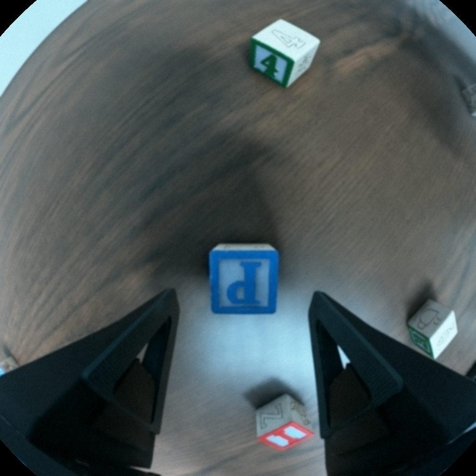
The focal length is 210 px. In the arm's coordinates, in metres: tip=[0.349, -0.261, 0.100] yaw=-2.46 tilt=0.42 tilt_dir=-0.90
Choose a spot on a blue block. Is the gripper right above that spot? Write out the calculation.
Blue block: pixel (235, 288)
Where the gripper would land: (244, 300)
Offset right in the picture ≈ -0.004 m
Offset up in the picture ≈ 0.006 m
Picture right, in the arm's axes = (cos(yaw), sin(yaw)) = (cos(-2.46), sin(-2.46)) = (-0.777, -0.630)
Picture up, in the arm's axes = (-sin(yaw), cos(yaw)) = (0.630, -0.777)
Move = offset right * picture right + offset up * picture up = -0.004 * (-0.777, -0.630) + 0.006 * (0.630, -0.777) = (0.007, -0.002) m
New position = tip + move = (0.349, -0.261) + (0.007, -0.002) = (0.356, -0.263) m
Length of the move = sqrt(0.007^2 + (-0.002)^2) = 0.007 m
Lined up (within 0.02 m)? 0.007 < 0.02, so yes
